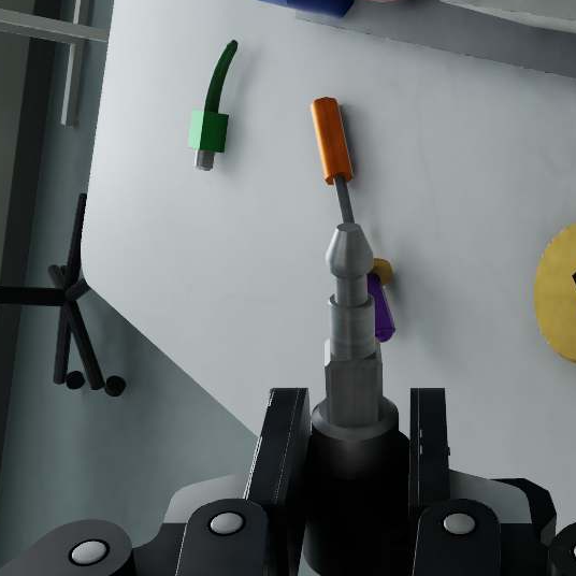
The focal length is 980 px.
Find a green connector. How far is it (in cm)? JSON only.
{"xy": [204, 123], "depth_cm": 57.6}
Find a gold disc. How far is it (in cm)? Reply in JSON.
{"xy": [570, 278], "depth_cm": 33.1}
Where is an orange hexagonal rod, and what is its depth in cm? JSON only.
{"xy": [337, 152], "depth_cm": 46.4}
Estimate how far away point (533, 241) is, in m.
0.365
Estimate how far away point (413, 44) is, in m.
0.435
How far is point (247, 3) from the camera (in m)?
0.574
